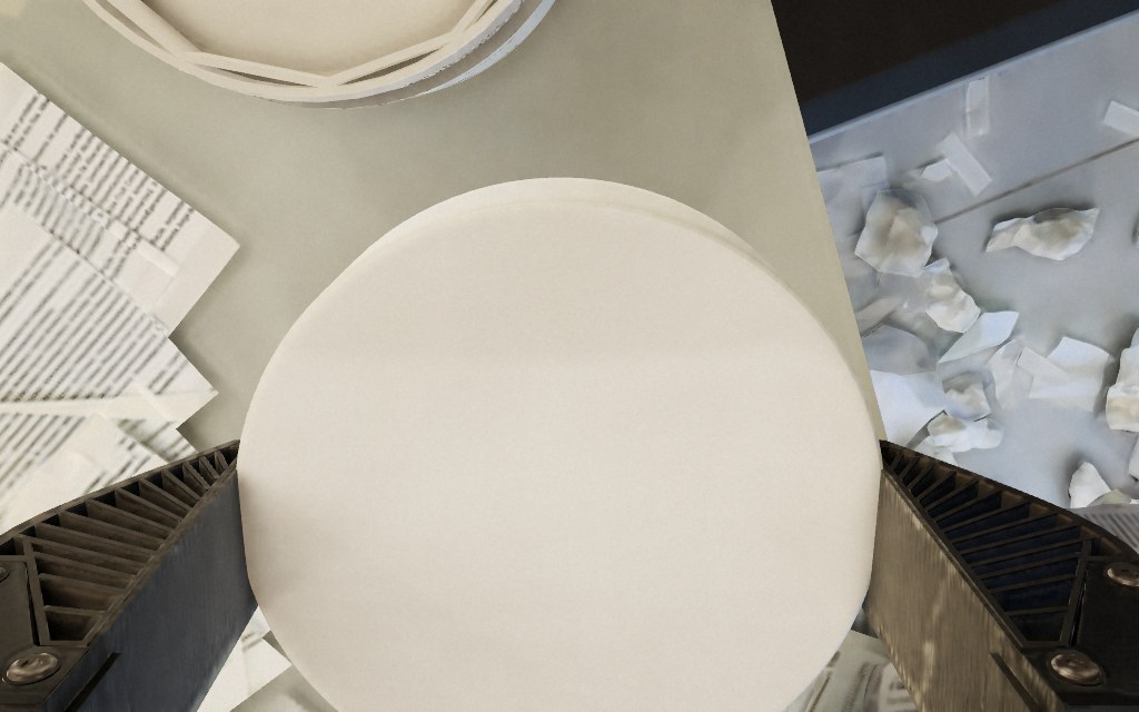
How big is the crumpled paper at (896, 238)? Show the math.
Physical size ≈ 8.2 cm
Edges: (886, 271), (912, 192)
Size in pixels = √((912 − 886)² + (271 − 192)²) = 83 px
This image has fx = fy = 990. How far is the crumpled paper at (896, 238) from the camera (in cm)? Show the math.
Distance = focal length × physical size ÷ size in pixels = 990 × 8.2 ÷ 83 = 97.8 cm
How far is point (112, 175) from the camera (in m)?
0.253
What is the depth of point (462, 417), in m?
0.148
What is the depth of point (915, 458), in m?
0.154
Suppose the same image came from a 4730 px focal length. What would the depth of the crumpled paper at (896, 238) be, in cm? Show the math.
Distance = focal length × physical size ÷ size in pixels = 4730 × 8.2 ÷ 83 = 467.3 cm
